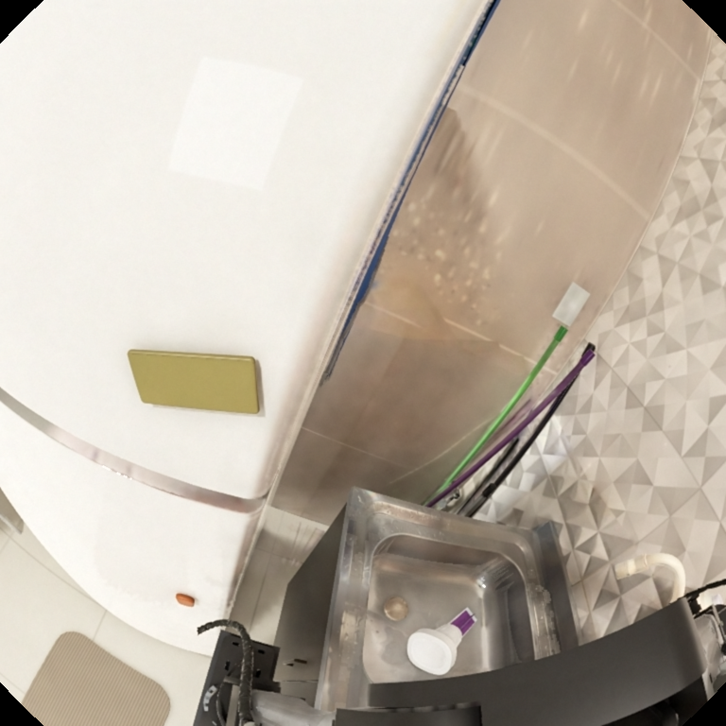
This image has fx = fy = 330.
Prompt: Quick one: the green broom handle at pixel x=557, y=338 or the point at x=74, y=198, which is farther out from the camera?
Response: The green broom handle at pixel x=557, y=338 is further.

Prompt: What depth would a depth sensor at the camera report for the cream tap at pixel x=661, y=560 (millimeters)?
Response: Around 246 mm.

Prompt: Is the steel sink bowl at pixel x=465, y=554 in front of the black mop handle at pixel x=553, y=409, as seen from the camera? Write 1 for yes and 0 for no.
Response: 1

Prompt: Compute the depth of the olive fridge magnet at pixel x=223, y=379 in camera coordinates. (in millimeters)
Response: I'd say 124 mm.

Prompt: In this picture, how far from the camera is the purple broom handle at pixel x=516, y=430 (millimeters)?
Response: 906 mm, roughly.

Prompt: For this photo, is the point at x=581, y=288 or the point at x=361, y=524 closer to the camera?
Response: The closer one is the point at x=361, y=524.

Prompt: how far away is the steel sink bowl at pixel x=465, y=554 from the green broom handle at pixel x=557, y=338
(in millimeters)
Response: About 628 mm, straight-line.

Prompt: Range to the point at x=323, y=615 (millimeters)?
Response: Close to 490 mm.

